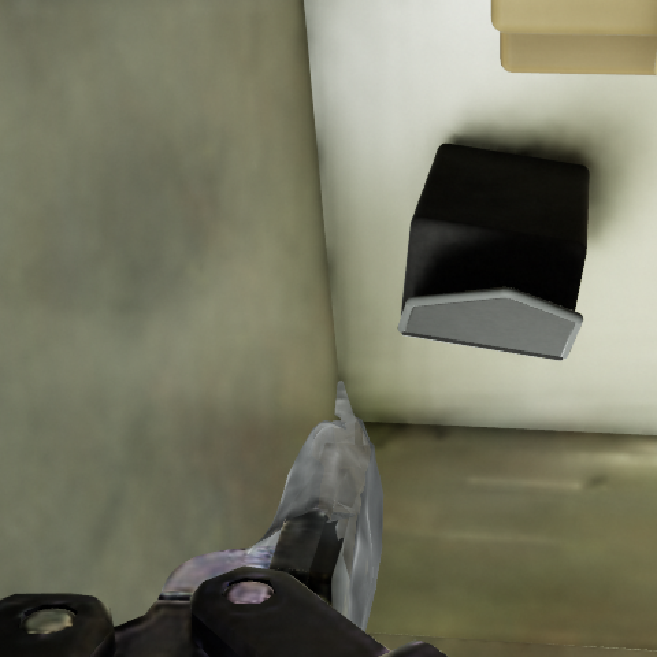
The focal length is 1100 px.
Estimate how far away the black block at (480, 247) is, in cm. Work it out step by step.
Physical size ≈ 6.0 cm
Opposite edges: (409, 237), (584, 264)
Size in the image = √((584 - 409)² + (264 - 237)²) = 177 px
Distance from the camera = focal length · physical size / size in the image = 1100 · 6.0 / 177 = 37.3 cm
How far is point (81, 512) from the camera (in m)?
0.24
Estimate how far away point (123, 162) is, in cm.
26.1
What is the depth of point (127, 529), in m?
0.27
